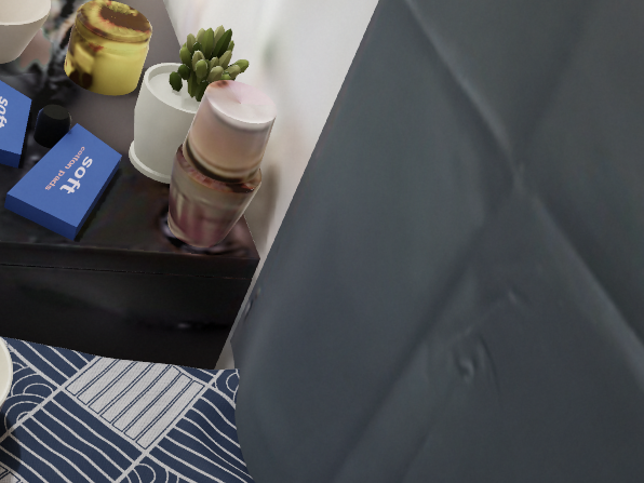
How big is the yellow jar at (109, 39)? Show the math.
Actual span ≈ 8.2 cm
Edges: (96, 92), (119, 3)
Span in the image = √((119 - 96)² + (92 - 3)²) = 92 px
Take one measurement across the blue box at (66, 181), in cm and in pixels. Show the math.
Actual span ≈ 5.2 cm
Edges: (37, 163), (98, 200)
Span in the image = √((98 - 37)² + (200 - 163)²) = 71 px
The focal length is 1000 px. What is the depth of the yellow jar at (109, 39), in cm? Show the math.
Depth = focal length · actual span / span in the image = 1000 · 8.2 / 92 = 89.1 cm
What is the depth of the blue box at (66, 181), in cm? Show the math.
Depth = focal length · actual span / span in the image = 1000 · 5.2 / 71 = 73.2 cm
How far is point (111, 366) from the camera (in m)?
0.71
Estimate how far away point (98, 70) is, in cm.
84.1
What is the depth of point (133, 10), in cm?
86.8
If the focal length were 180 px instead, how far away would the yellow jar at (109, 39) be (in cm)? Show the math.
Depth = focal length · actual span / span in the image = 180 · 8.2 / 92 = 16.0 cm
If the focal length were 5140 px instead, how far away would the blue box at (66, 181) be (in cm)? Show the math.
Depth = focal length · actual span / span in the image = 5140 · 5.2 / 71 = 376.5 cm
